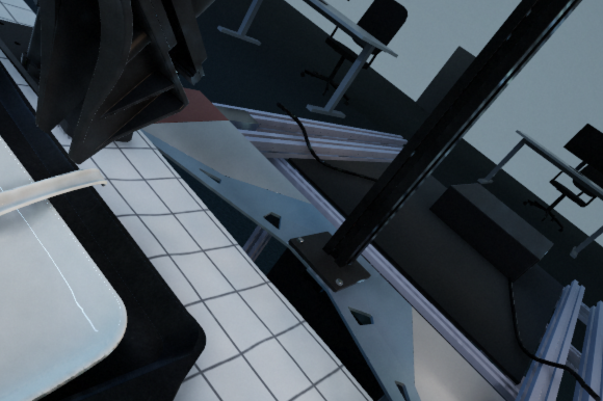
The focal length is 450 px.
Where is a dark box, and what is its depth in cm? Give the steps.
Location: (491, 216)
Edge pixels: (447, 188), (534, 264)
Size in the image = sqrt((534 - 447)**2 + (264 - 188)**2) = 116 px
True size ~ 22.9 cm
Distance from the camera = focal length * true size / size in the image = 450 * 22.9 / 116 = 88.8 cm
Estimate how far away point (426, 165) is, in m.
0.42
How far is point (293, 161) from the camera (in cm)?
78.9
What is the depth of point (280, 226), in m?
0.50
